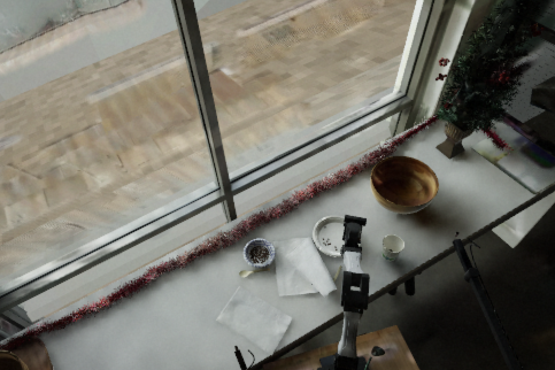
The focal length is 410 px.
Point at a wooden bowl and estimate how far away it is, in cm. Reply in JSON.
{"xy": [402, 174], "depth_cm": 207.5}
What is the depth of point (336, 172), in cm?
218.9
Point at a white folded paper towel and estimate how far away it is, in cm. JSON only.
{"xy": [293, 267], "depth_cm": 189.6}
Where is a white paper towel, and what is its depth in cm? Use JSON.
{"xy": [247, 311], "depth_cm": 179.8}
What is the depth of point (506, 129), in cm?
220.7
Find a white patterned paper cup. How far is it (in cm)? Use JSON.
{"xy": [390, 241], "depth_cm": 183.9}
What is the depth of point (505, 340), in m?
1.226
